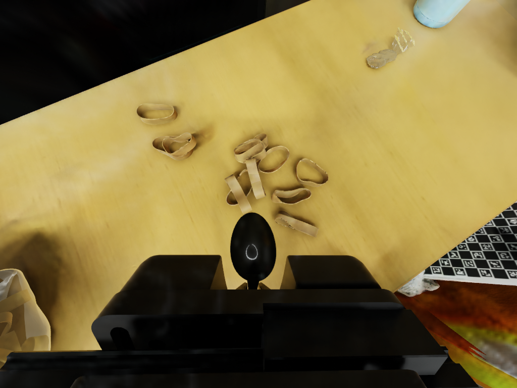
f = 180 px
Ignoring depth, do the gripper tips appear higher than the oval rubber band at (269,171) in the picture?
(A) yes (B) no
(B) no

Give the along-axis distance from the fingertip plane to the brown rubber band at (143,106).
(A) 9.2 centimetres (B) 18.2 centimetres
(B) 18.2 centimetres

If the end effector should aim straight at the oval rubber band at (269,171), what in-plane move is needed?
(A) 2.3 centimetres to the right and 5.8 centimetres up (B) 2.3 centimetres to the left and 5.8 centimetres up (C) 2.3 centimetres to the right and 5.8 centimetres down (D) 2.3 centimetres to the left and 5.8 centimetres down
(A) 2.3 centimetres to the right and 5.8 centimetres up

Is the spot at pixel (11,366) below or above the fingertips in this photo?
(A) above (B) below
(B) below

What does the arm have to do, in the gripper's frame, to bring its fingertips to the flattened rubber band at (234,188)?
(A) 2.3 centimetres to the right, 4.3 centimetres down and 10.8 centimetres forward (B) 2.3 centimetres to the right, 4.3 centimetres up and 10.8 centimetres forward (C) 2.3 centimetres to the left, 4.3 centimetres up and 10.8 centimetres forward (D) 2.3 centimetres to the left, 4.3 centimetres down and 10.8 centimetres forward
(C) 2.3 centimetres to the left, 4.3 centimetres up and 10.8 centimetres forward

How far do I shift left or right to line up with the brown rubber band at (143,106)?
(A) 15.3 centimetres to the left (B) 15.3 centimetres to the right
(A) 15.3 centimetres to the left

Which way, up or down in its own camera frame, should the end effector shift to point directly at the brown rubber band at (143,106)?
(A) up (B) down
(A) up

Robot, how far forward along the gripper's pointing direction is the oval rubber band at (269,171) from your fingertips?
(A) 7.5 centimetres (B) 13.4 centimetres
(B) 13.4 centimetres

